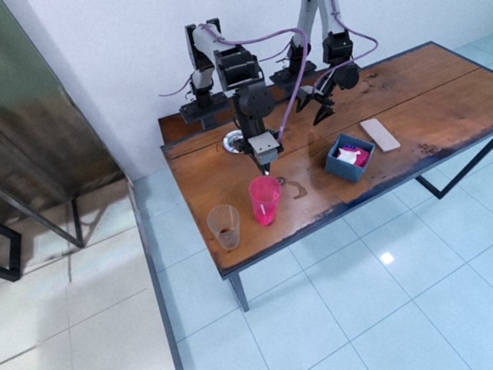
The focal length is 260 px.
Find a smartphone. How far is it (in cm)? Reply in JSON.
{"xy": [386, 145], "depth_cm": 93.8}
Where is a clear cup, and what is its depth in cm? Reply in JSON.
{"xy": [225, 225], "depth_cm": 76.7}
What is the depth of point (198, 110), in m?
1.081
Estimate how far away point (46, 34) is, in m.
1.082
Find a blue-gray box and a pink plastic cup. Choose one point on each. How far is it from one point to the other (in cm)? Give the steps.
Blue-gray box: pixel (334, 168), depth ≈ 86.5 cm
Pink plastic cup: pixel (262, 204), depth ≈ 66.7 cm
Offset across the image ≈ 27.6 cm
Depth offset = 86.5 − 66.7 = 19.8 cm
Straight-line distance = √(offset across the image² + depth offset²) = √(27.6² + 19.8²) = 34.0 cm
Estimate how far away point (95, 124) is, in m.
1.453
